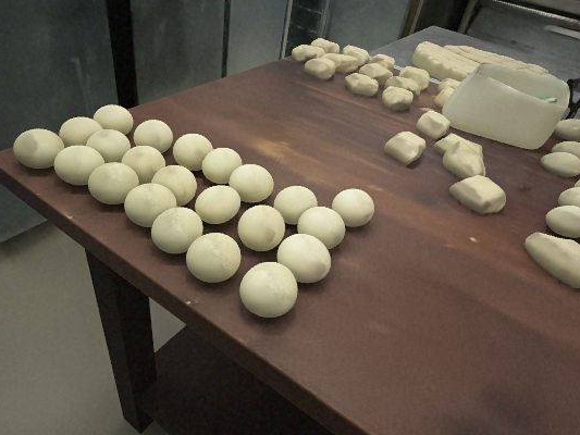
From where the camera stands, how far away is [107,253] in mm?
452

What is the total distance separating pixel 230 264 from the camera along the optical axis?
0.411 metres

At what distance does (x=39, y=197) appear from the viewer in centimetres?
49.0

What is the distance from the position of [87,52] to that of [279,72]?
2.432 ft

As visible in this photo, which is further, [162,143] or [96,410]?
[96,410]

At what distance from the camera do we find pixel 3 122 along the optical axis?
1.157 metres

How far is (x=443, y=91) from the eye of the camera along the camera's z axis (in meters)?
0.926

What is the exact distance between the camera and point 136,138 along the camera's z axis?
57.8 centimetres

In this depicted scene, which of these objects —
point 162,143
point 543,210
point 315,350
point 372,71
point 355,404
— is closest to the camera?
point 355,404

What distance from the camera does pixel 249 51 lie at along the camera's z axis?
206.0 cm

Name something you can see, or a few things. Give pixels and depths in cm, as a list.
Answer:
- translucent plastic tub (516, 110): 78.6 cm
- dough ball (224, 256): 40.9 cm

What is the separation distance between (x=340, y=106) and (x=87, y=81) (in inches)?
37.39

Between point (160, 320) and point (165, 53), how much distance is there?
1017mm

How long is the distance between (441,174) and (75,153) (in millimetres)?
566

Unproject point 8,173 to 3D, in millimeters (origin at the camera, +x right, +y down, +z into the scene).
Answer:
(-368, -58, 515)

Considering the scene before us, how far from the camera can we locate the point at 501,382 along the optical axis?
394mm

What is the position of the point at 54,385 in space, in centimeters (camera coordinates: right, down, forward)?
(-66.4, 47.5, 111.7)

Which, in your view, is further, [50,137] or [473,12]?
[473,12]
